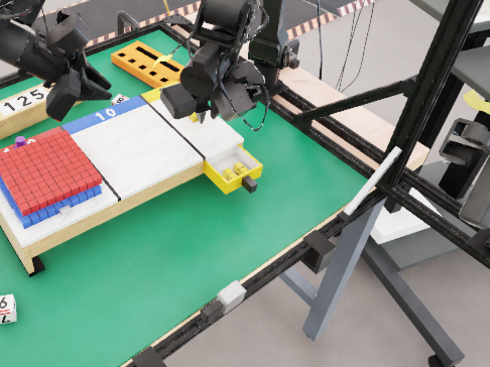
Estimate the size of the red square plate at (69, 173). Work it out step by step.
True size ≈ 14.1 cm
Edge pixels: (7, 187), (84, 154)
Size in the image = √((84 − 7)² + (187 − 154)²) = 84 px
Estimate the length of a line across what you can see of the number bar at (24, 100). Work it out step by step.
True size ≈ 10.9 cm
Edge pixels: (0, 110), (46, 91)
Size in the image = √((46 − 0)² + (110 − 91)²) = 50 px
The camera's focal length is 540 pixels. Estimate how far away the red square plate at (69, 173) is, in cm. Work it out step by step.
Distance from the camera = focal length × true size / size in the image = 540 × 14.1 / 84 = 90.6 cm
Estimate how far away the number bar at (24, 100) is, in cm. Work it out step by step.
Distance from the camera = focal length × true size / size in the image = 540 × 10.9 / 50 = 117.7 cm
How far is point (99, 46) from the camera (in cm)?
137.3
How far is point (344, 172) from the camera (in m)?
1.090
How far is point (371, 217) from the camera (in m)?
1.276
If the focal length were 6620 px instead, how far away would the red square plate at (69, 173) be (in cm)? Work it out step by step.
Distance from the camera = focal length × true size / size in the image = 6620 × 14.1 / 84 = 1111.2 cm
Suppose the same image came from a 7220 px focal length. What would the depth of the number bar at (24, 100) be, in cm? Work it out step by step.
Distance from the camera = focal length × true size / size in the image = 7220 × 10.9 / 50 = 1574.0 cm
